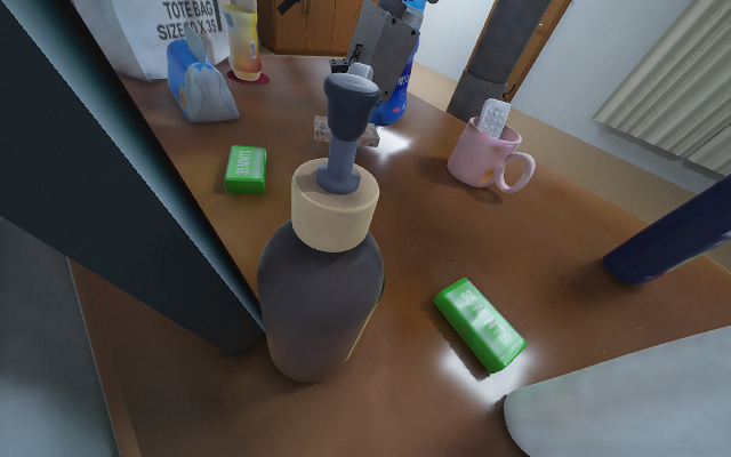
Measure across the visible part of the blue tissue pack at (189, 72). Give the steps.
Physical size ≈ 15.2 cm
Endpoints: (171, 41), (218, 120)
Size in pixels = √((218 - 171)² + (120 - 41)²) = 92 px
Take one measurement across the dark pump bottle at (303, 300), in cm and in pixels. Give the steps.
Physical size ≈ 6.1 cm
Endpoints: (258, 293), (372, 312)
Size in pixels = √((372 - 258)² + (312 - 293)²) = 116 px
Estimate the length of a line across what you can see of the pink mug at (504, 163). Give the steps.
Physical size ≈ 13.7 cm
Endpoints: (458, 140), (531, 176)
Size in pixels = √((531 - 458)² + (176 - 140)²) = 81 px
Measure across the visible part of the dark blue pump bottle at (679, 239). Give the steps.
Physical size ≈ 6.5 cm
Endpoints: (664, 215), (693, 259)
Size in pixels = √((693 - 664)² + (259 - 215)²) = 53 px
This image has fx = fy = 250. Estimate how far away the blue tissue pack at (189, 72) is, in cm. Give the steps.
Depth = focal length · physical size / size in pixels = 250 · 15.2 / 92 = 41.3 cm
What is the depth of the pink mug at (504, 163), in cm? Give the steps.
Depth = focal length · physical size / size in pixels = 250 · 13.7 / 81 = 42.3 cm
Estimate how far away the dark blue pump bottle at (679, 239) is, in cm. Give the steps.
Depth = focal length · physical size / size in pixels = 250 · 6.5 / 53 = 30.7 cm
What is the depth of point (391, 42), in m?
0.29
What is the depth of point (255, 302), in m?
0.18
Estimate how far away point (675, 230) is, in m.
0.31
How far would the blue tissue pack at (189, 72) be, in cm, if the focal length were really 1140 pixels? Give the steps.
Depth = focal length · physical size / size in pixels = 1140 · 15.2 / 92 = 188.3 cm
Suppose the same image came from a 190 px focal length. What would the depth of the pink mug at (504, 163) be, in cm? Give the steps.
Depth = focal length · physical size / size in pixels = 190 · 13.7 / 81 = 32.1 cm
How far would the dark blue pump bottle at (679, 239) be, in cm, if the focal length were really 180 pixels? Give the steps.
Depth = focal length · physical size / size in pixels = 180 · 6.5 / 53 = 22.1 cm
